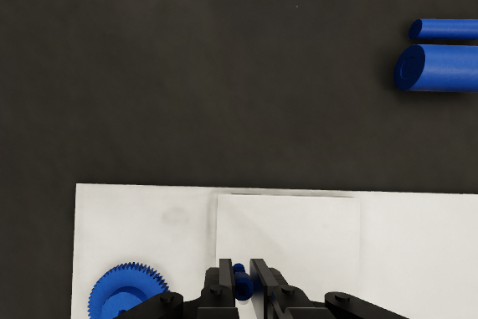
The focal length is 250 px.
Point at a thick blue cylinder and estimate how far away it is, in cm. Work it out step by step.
Position in the image: (447, 74)
Opposite edges: (437, 91), (438, 45)
Size in the image = sqrt((438 - 437)^2 + (91 - 45)^2) = 46 px
True size: about 3.2 cm
Distance from the camera = focal length * true size / size in the image = 250 * 3.2 / 46 = 17.4 cm
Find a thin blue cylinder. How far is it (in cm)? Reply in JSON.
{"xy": [437, 27], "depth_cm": 19.2}
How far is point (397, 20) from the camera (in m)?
0.207
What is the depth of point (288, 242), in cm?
18.4
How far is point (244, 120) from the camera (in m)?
0.207
